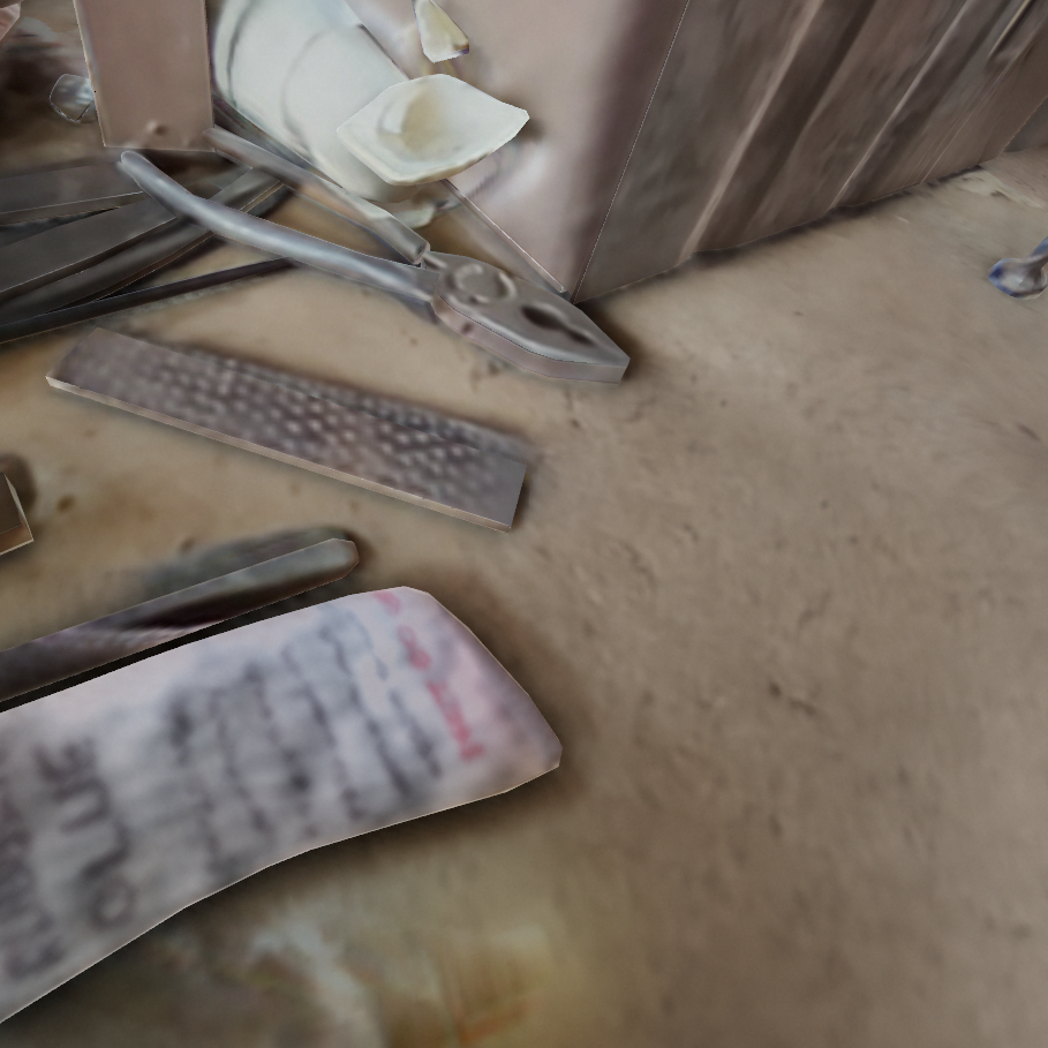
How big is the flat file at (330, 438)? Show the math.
True size ≈ 15.3 cm
Edge pixels: (68, 354), (517, 499)
Size in the image = √((517 - 68)² + (499 - 354)²) = 472 px
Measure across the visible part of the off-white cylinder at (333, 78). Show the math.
True size ≈ 6.2 cm
Edge pixels: (289, 149), (366, 27)
Size in the image = √((366 - 289)² + (149 - 27)²) = 144 px
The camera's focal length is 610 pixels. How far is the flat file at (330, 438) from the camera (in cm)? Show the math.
Depth = focal length × true size / size in the image = 610 × 15.3 / 472 = 19.8 cm
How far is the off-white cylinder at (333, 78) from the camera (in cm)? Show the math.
Depth = focal length × true size / size in the image = 610 × 6.2 / 144 = 26.3 cm
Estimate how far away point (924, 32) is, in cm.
29.1
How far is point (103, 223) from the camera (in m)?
0.241
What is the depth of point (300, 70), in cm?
25.9
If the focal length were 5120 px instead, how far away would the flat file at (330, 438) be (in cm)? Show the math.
Depth = focal length × true size / size in the image = 5120 × 15.3 / 472 = 166.0 cm
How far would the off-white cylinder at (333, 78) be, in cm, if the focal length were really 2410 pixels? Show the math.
Depth = focal length × true size / size in the image = 2410 × 6.2 / 144 = 103.8 cm
